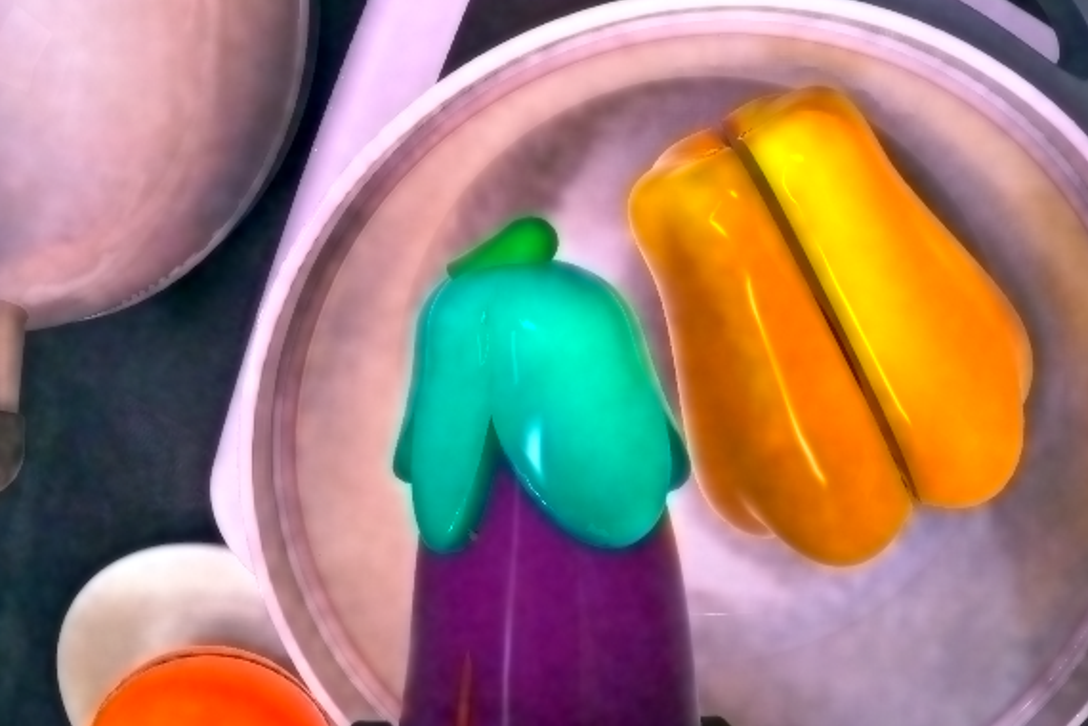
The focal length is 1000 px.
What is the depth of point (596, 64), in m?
0.11
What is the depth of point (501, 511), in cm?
7.6
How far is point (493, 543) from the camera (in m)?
0.08
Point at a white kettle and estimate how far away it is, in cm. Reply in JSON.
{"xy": [157, 33], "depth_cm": 13.9}
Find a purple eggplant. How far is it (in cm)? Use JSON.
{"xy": [525, 654], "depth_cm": 7.7}
